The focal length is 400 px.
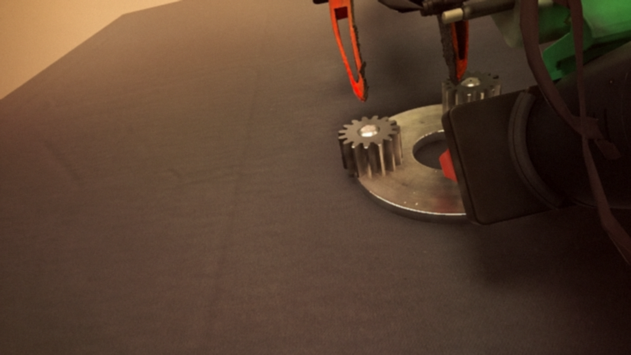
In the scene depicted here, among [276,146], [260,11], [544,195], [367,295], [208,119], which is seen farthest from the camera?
[260,11]

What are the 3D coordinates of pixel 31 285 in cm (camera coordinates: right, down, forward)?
(-18.8, 7.2, 26.6)

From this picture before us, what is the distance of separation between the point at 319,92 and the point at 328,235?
8.58 inches

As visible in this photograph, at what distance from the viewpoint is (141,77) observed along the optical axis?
602 millimetres

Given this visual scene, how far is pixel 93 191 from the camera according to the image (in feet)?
1.156

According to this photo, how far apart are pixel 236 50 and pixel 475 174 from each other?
527mm

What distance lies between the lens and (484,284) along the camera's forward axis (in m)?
0.198

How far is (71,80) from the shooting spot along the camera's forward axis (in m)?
0.673

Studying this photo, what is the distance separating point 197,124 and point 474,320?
0.332 m

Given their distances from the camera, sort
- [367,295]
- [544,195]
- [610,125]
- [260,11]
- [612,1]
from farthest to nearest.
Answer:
[260,11]
[367,295]
[544,195]
[612,1]
[610,125]

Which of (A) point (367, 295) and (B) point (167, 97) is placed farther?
(B) point (167, 97)

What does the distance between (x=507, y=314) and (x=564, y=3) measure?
0.130 m

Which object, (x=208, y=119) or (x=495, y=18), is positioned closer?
(x=495, y=18)

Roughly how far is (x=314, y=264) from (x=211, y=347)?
0.226 feet

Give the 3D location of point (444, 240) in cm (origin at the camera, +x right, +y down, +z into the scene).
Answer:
(7.2, 3.5, 22.6)

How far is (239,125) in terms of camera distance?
40.0cm

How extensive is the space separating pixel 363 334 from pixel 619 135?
0.429 ft

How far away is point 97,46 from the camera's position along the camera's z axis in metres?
0.854

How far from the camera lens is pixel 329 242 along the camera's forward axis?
0.243 meters

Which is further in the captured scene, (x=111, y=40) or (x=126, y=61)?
(x=111, y=40)

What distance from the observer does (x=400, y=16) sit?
58.9 centimetres

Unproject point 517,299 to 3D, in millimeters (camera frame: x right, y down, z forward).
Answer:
(94, 57, 188)

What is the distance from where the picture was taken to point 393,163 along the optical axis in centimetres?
26.9
